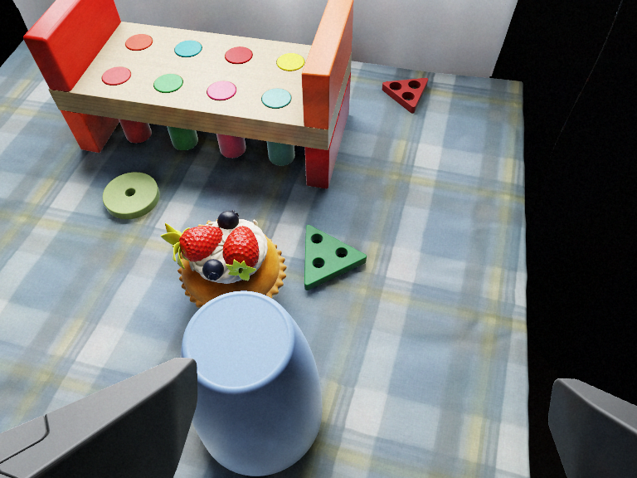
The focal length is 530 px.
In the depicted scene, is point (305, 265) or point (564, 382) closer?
point (564, 382)

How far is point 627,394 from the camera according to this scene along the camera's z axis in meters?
0.945

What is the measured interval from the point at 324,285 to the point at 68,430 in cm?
31.1

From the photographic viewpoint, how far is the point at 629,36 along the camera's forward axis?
60.1 centimetres

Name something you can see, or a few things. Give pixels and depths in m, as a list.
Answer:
- wooden bench (259, 74): 0.412 m
- strawberry cupcake (230, 257): 0.311 m
- red triangle (401, 95): 0.483 m
- green triangle (325, 255): 0.385 m

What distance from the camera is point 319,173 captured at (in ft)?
1.367

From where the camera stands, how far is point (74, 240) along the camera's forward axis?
404mm

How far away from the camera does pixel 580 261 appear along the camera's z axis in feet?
2.931

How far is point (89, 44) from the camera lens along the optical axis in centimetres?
41.5

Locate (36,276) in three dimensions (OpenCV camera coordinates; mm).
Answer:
(-204, 27, 385)

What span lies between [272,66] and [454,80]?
0.189 meters

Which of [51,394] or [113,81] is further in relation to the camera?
[113,81]

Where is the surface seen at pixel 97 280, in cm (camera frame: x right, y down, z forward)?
(-15.9, 3.0, 38.3)

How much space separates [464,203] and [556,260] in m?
0.583

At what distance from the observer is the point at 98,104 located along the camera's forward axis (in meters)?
0.405

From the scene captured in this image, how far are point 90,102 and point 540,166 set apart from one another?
633mm

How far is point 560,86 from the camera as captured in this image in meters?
0.680

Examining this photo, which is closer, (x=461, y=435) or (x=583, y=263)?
(x=461, y=435)
